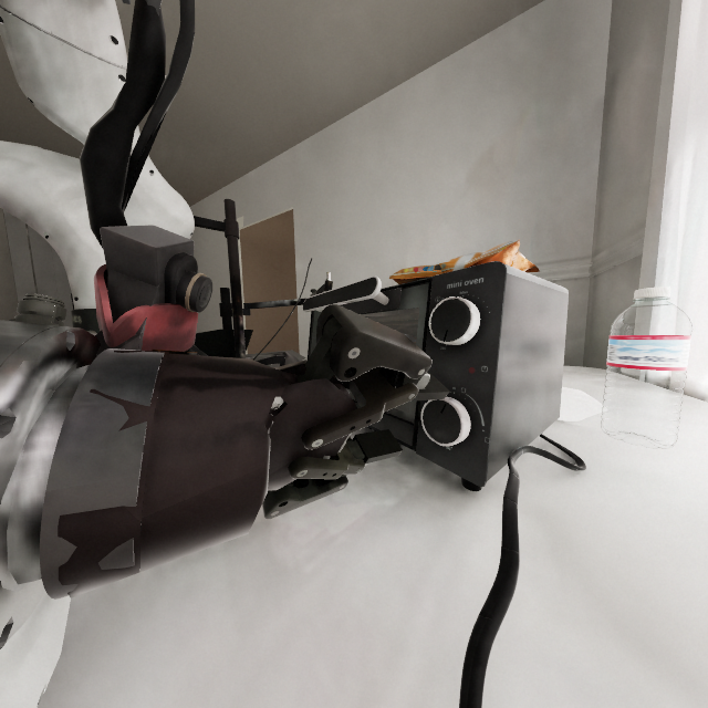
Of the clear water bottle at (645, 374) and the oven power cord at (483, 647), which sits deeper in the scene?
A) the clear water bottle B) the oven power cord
A
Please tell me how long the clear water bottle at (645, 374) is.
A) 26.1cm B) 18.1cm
B
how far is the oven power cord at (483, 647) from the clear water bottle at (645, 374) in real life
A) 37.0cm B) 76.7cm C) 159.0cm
A
